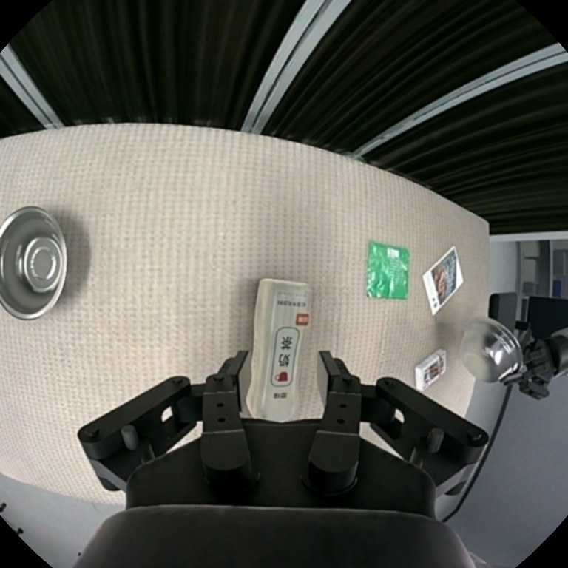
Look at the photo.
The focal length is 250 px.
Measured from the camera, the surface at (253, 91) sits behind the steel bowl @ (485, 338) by 16.4 cm.
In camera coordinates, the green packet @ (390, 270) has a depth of 38.7 cm.
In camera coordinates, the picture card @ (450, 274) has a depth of 46.1 cm.
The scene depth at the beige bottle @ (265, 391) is 27.2 cm.
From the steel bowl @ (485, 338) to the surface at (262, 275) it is 33.6 cm.
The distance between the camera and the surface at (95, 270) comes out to 24.6 cm.
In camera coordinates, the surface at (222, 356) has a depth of 30.8 cm.
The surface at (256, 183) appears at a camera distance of 31.2 cm.
